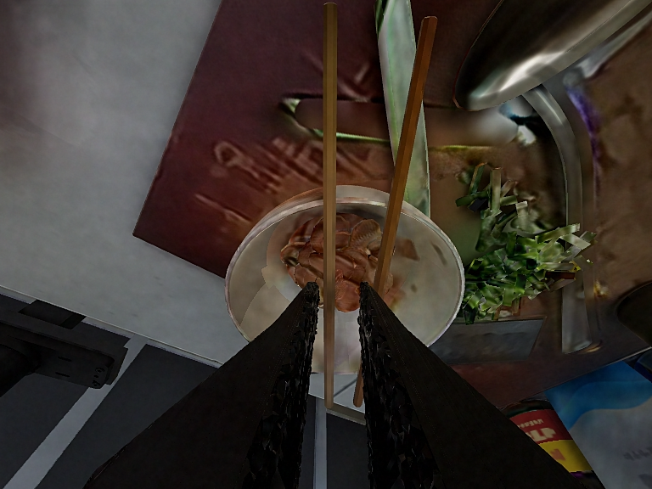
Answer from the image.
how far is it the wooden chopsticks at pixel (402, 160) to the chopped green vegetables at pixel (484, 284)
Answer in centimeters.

15.8 centimeters.

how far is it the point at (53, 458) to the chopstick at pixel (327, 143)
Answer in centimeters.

112.6 centimeters.

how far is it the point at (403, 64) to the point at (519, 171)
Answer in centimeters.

11.5 centimeters.

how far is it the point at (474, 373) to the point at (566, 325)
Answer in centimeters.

11.5 centimeters.

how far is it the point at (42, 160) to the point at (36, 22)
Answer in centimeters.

8.8 centimeters.

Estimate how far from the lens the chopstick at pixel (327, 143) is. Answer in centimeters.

8.5 centimeters.

